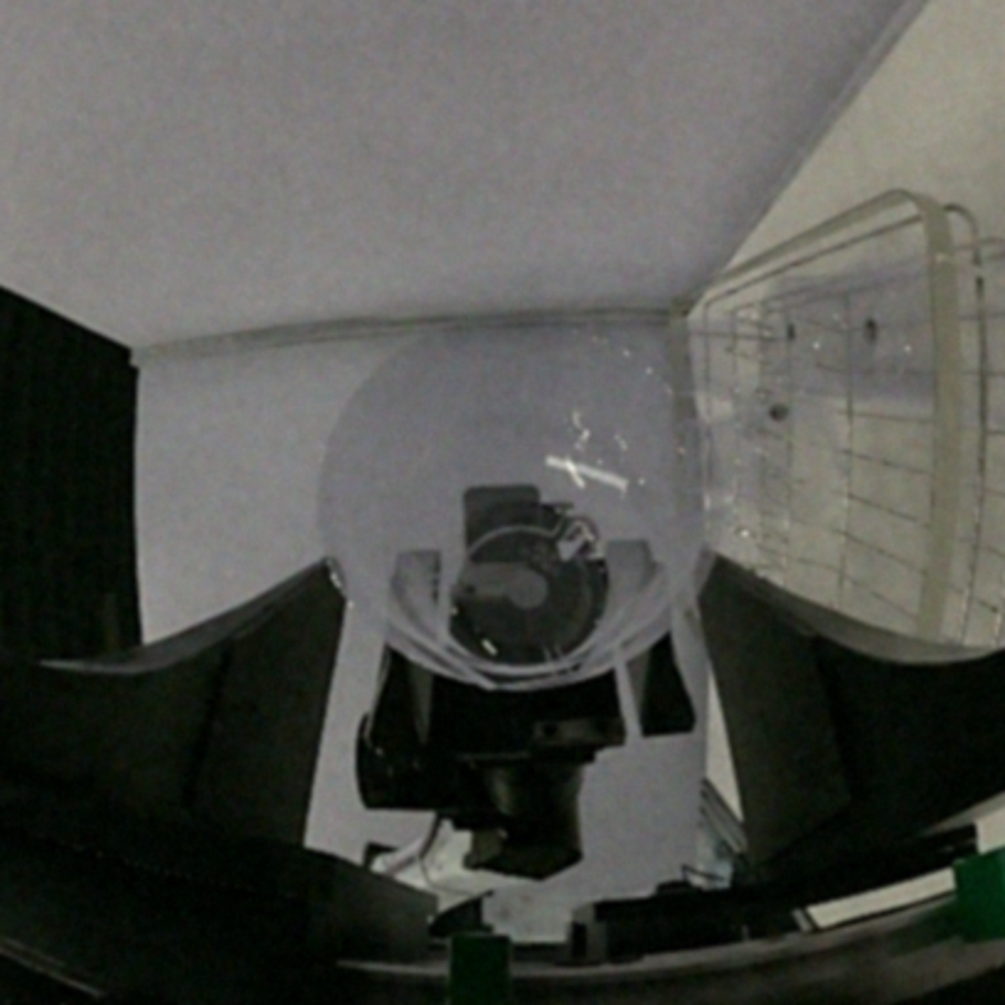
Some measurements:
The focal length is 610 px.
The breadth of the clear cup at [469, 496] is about 82mm.
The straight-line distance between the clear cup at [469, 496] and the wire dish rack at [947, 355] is 182mm.
